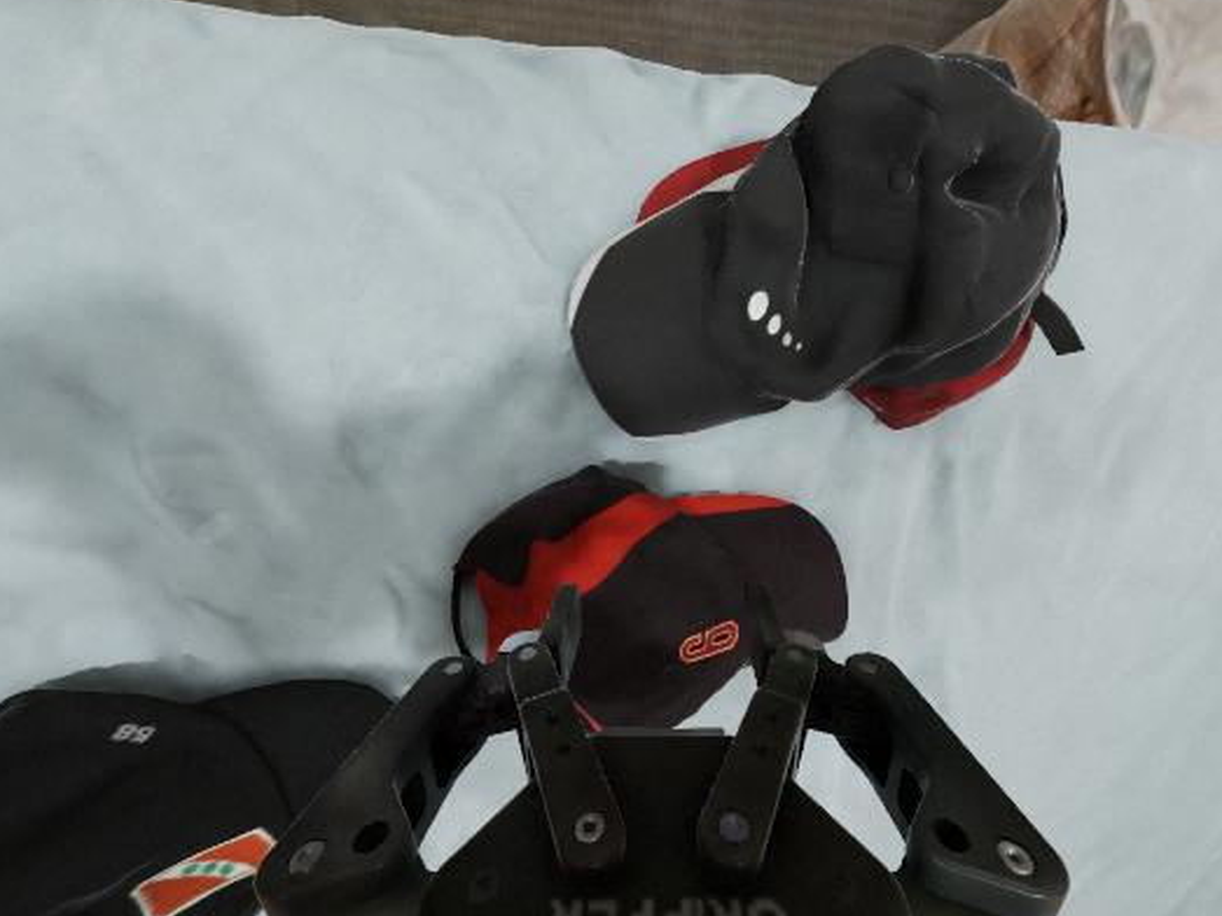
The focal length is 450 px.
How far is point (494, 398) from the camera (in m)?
0.290
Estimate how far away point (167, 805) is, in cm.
24.6
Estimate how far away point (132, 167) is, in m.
0.219
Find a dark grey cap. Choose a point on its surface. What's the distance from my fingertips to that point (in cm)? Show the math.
Where the fingertips would meet: at (663, 600), depth ≈ 18.2 cm
Dark grey cap: at (879, 272), depth ≈ 21.8 cm
Forward = object depth − fingertip depth = 21.8 − 18.2 = 3.6 cm
Right of the fingertips ≈ 10.5 cm
Down from the fingertips ≈ -14.8 cm
Distance = √(forward² + right² + down²) = √(3.6² + 10.5² + (-14.8)²) = 18.5 cm
